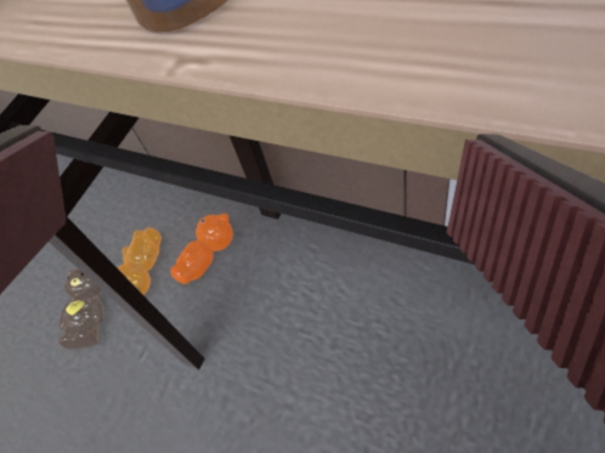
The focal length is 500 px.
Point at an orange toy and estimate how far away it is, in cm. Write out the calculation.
Pixel: (209, 235)
Edge pixels: (183, 283), (225, 213)
Span in the image = √((225 − 183)² + (283 − 213)²) = 82 px
Actual span ≈ 16.6 cm
Depth = focal length × actual span / span in the image = 500 × 16.6 / 82 = 101.2 cm
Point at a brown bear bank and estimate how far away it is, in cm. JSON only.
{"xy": [74, 315], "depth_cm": 100.7}
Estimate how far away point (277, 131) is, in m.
0.202
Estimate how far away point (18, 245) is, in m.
0.093
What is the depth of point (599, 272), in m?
0.064
